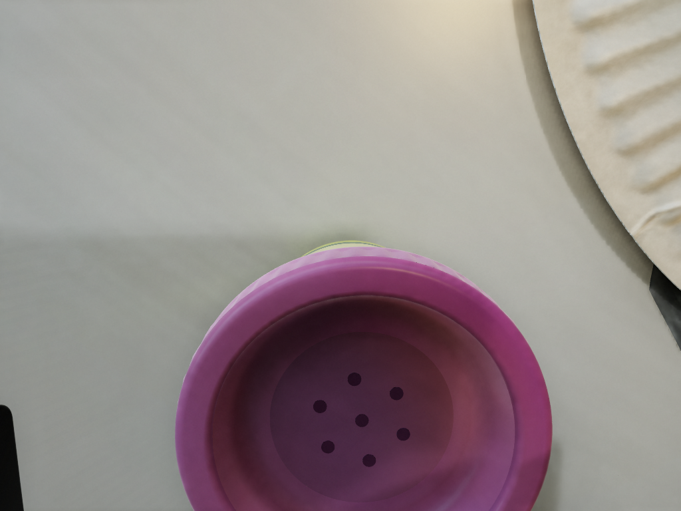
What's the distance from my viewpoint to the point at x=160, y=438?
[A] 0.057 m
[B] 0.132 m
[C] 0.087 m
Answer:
B
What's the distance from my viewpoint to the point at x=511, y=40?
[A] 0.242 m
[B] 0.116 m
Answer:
B
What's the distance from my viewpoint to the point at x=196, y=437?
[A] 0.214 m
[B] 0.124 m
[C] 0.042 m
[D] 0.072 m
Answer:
D
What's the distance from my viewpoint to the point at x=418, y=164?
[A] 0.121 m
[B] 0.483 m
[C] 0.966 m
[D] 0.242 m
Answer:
A
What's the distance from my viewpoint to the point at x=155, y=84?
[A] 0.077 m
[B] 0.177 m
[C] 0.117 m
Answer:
C
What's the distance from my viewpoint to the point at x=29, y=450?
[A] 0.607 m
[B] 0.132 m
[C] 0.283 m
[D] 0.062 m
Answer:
B
